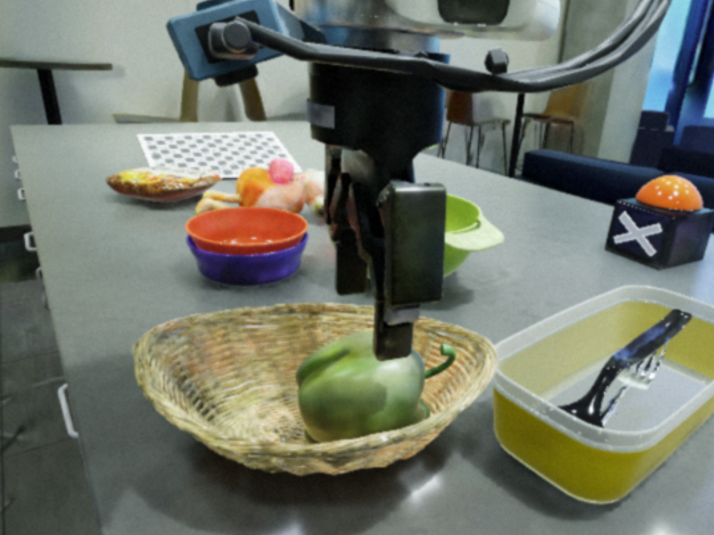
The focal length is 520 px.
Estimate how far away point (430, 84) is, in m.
0.259
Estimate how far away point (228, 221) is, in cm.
66.6
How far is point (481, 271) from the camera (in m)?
0.686
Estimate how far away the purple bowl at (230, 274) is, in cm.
57.0
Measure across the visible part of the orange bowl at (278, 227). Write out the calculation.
Physical span ≈ 13.6 cm
Opposite edges: (186, 230), (306, 230)
Span in pixels = 306 - 186 = 120 px
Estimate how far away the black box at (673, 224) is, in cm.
74.1
